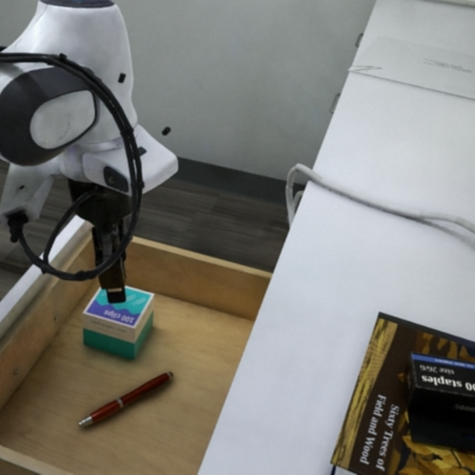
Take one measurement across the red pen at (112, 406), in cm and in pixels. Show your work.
True size ≈ 13.3 cm
Edge pixels: (79, 425), (173, 374)
Apparent size = √((173 - 79)² + (425 - 374)²) = 107 px
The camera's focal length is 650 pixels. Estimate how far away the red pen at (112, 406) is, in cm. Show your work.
Depth = focal length · true size / apparent size = 650 · 13.3 / 107 = 80.8 cm
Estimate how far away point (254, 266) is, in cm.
214.0
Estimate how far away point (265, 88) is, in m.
2.23
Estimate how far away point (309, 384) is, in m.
0.62
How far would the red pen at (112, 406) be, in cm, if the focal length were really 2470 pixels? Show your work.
Depth = focal length · true size / apparent size = 2470 · 13.3 / 107 = 307.0 cm
